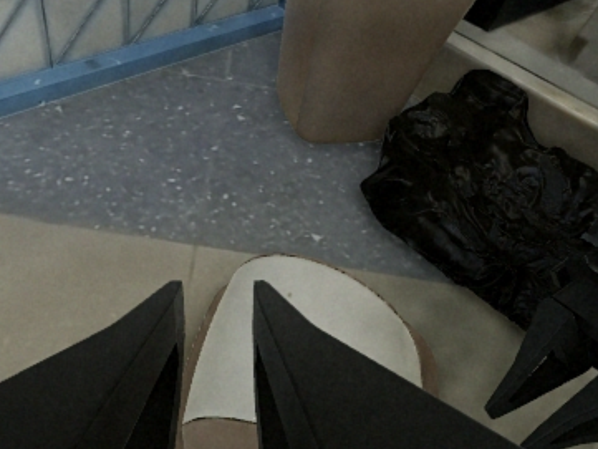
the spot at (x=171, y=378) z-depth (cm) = 9.5
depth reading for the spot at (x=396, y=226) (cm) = 55.6
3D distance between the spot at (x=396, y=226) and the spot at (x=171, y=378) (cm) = 47.8
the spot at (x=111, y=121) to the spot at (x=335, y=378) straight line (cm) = 59.4
